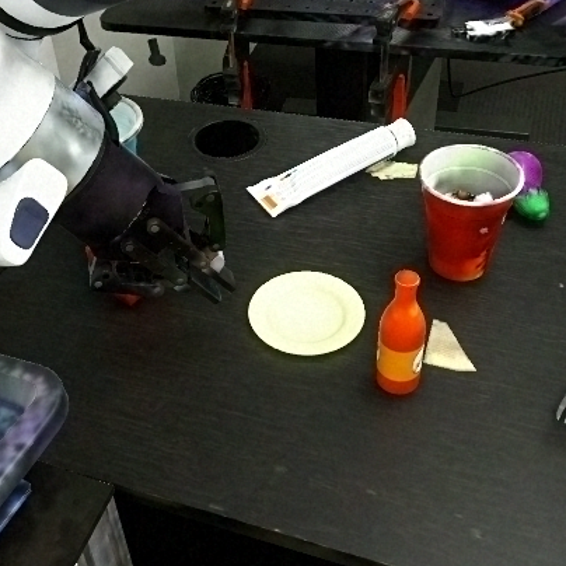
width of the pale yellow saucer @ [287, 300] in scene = 10 cm
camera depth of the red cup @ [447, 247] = 71 cm
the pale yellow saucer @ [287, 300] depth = 74 cm
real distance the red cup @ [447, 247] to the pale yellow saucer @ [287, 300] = 14 cm
